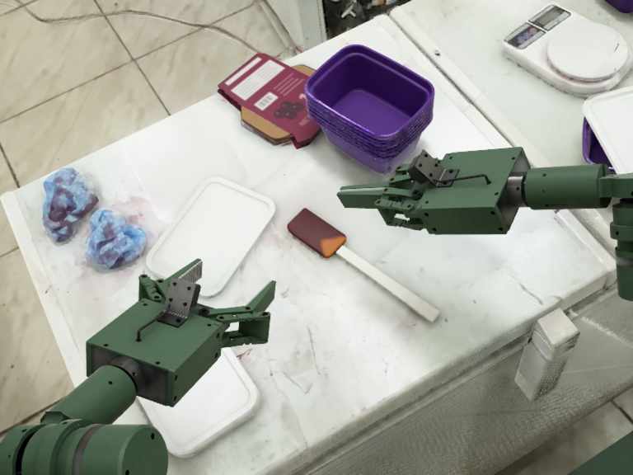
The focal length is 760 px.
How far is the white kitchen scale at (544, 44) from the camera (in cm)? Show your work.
Physical size ≈ 18.2 cm
Edge pixels: (520, 25), (623, 77)
Size in pixels = √((623 − 520)² + (77 − 25)²) = 115 px
Distance from the camera = focal length × physical size ÷ size in pixels = 760 × 18.2 ÷ 115 = 120.3 cm
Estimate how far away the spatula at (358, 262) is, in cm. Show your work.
Physical size ≈ 25.3 cm
Edge pixels: (293, 218), (437, 316)
Size in pixels = √((437 − 293)² + (316 − 218)²) = 174 px
Distance from the camera = focal length × physical size ÷ size in pixels = 760 × 25.3 ÷ 174 = 110.5 cm
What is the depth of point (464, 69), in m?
1.22
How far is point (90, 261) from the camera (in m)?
1.08
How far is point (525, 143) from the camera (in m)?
1.13
